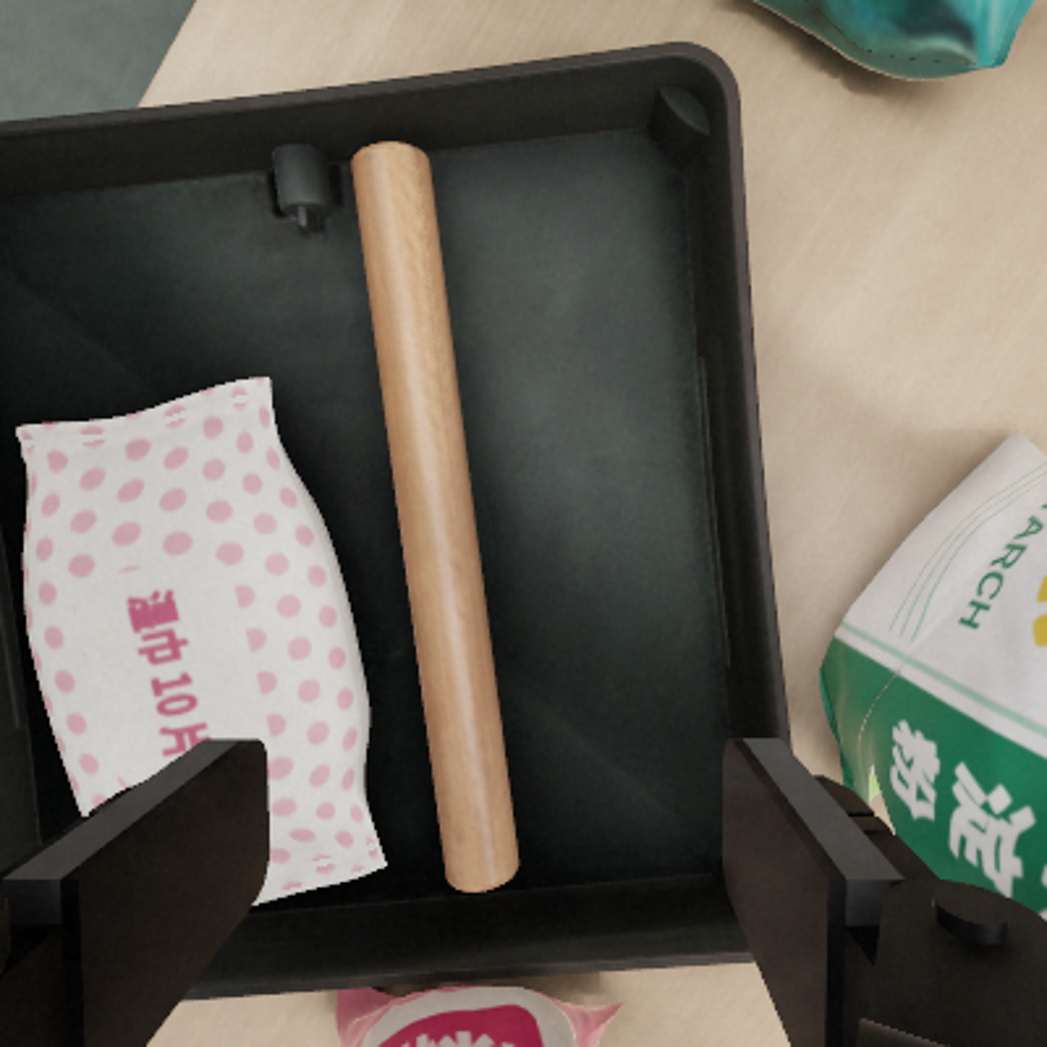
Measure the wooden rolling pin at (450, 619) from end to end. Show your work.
Physical size ~ 23.9 cm
Opposite edges: (387, 141), (487, 889)
Size in the image = sqrt((487 - 387)**2 + (889 - 141)**2) = 755 px
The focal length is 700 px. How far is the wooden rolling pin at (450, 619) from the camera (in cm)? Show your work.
Depth = focal length * physical size / size in the image = 700 * 23.9 / 755 = 22.2 cm
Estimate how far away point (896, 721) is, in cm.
19.9
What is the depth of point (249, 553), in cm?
22.4
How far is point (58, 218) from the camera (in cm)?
24.1
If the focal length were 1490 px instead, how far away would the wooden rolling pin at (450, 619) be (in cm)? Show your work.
Depth = focal length * physical size / size in the image = 1490 * 23.9 / 755 = 47.2 cm
